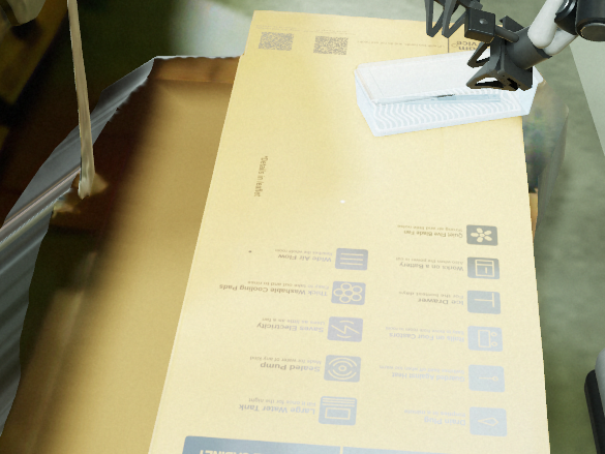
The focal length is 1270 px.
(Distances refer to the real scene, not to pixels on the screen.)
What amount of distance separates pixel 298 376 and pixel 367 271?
221 millimetres

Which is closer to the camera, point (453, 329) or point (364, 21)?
point (453, 329)

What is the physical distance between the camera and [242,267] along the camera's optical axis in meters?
1.756

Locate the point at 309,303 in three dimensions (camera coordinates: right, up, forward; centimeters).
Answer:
(1.0, -10.2, 170.1)

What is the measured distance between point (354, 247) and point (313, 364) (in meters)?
0.236

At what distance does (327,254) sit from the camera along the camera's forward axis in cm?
177.8

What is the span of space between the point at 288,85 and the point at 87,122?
0.518 metres

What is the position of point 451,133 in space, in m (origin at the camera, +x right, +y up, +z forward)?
(0.236, 0.148, 2.007)

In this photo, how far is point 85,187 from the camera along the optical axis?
245.4 centimetres

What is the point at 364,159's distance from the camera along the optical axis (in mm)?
1952

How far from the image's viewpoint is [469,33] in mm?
1819

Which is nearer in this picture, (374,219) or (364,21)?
(374,219)

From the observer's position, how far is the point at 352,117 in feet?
6.690

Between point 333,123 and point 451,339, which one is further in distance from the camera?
point 333,123

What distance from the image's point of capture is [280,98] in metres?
2.076

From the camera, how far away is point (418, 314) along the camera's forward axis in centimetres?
168.6

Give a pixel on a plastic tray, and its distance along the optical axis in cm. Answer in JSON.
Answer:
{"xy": [486, 102], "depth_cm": 200.6}

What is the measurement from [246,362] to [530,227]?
485 mm
